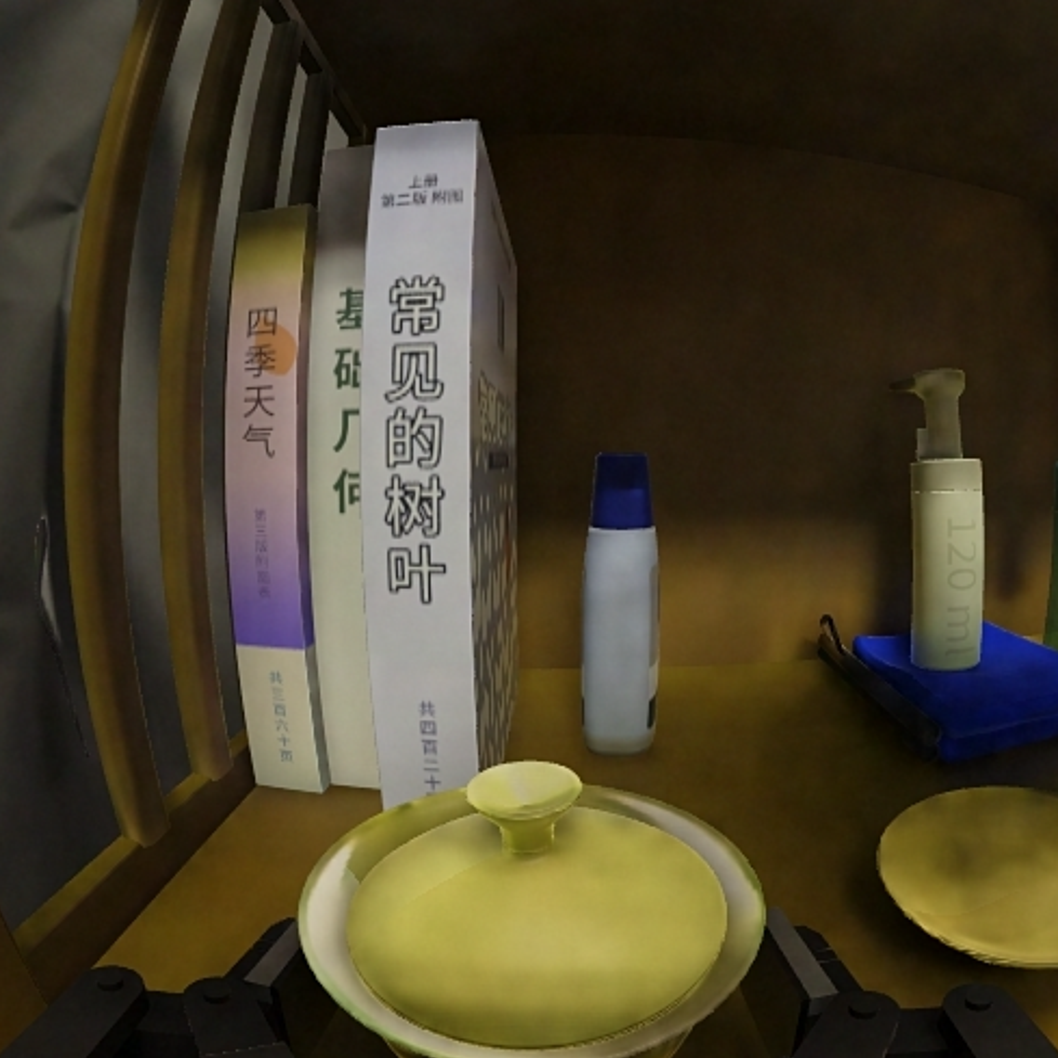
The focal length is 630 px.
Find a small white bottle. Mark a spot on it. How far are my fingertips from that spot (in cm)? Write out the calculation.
Where the fingertips would meet: at (545, 941), depth ≈ 11.5 cm
Small white bottle: at (615, 730), depth ≈ 26.7 cm
Ahead = object depth − fingertip depth = 26.7 − 11.5 = 15.2 cm
Right of the fingertips ≈ 2.6 cm
Down from the fingertips ≈ 0.4 cm
Straight-line distance = √(ahead² + right² + down²) = √(15.2² + 2.6² + 0.4²) = 15.4 cm
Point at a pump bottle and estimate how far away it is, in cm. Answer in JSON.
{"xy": [959, 567], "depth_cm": 31.5}
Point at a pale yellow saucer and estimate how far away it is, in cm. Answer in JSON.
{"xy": [1048, 862], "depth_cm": 13.7}
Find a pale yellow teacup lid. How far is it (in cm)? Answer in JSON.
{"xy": [498, 935], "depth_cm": 8.4}
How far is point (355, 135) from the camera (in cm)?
34.6
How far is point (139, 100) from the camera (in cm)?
13.1
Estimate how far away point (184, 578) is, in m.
0.19
